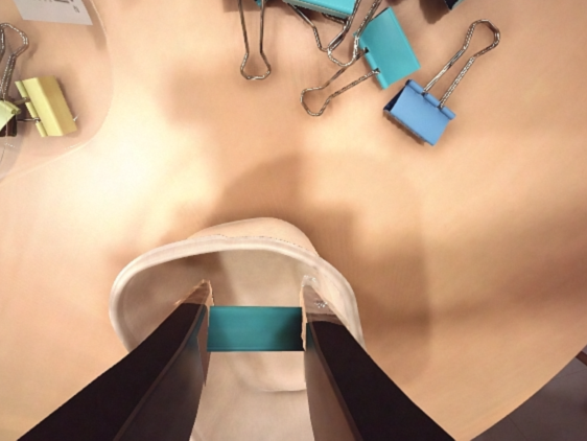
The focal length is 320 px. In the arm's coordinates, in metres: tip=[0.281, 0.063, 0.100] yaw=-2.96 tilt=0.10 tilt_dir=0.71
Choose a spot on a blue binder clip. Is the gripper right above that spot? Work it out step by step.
Blue binder clip: at (420, 122)
Going straight down, the gripper lands at: (269, 243)
Offset right in the picture ~ 0.061 m
Offset up in the picture ~ 0.037 m
Picture right, in the arm's axes = (cos(yaw), sin(yaw)) = (cos(-2.96), sin(-2.96)) = (-0.984, -0.181)
Picture up, in the arm's axes = (-sin(yaw), cos(yaw)) = (0.181, -0.984)
Move = offset right * picture right + offset up * picture up = 0.061 * (-0.984, -0.181) + 0.037 * (0.181, -0.984) = (-0.053, -0.047) m
New position = tip + move = (0.281, 0.063) + (-0.053, -0.047) = (0.228, 0.016) m
Distance to move = sqrt((-0.053)**2 + (-0.047)**2) = 0.071 m
Lined up (within 0.02 m)? 0.071 >= 0.02, so no
